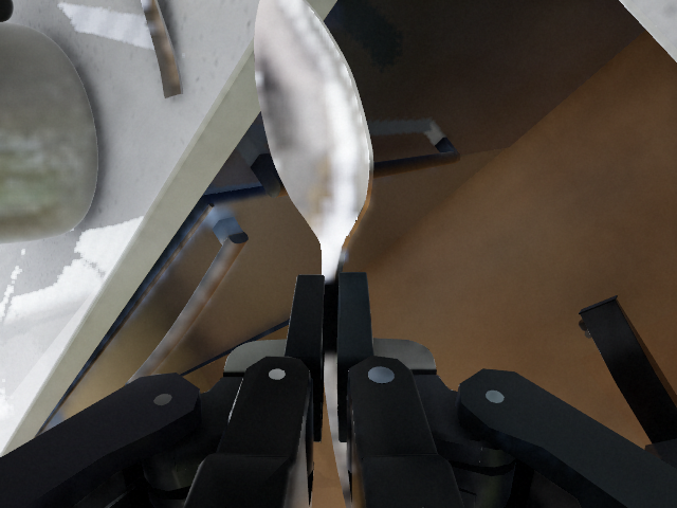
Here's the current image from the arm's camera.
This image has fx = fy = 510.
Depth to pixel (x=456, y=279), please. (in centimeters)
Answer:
Around 122.2cm.
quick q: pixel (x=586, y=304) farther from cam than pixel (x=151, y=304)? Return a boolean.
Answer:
True
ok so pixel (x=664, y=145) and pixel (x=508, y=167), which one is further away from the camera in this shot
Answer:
Pixel (x=508, y=167).
